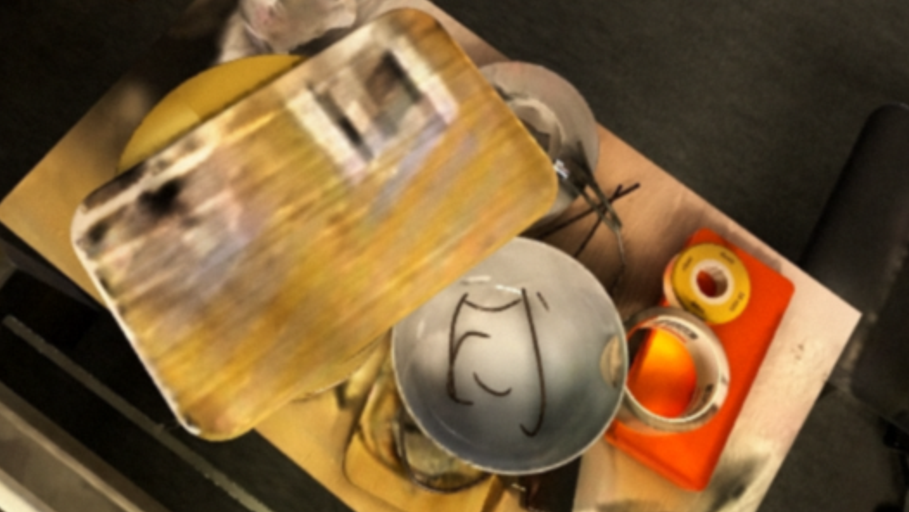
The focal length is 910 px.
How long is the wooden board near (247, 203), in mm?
The real-world length of the wooden board near (247, 203) comes to approximately 239 millimeters.
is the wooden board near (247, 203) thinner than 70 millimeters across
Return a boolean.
false
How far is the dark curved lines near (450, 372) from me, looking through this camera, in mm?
From the viewpoint of this photo, the dark curved lines near (450, 372) is 733 millimeters away.
